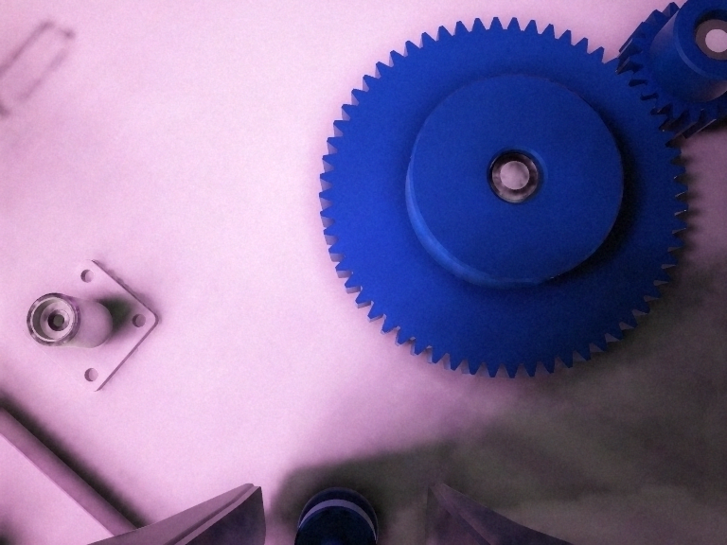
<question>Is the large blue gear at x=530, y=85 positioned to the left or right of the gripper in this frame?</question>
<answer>Right</answer>
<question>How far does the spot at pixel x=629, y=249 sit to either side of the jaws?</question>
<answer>Right by 4.8 centimetres</answer>
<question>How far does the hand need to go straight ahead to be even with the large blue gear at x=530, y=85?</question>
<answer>3.2 centimetres</answer>
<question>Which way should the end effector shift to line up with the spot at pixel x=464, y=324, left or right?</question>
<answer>Right</answer>
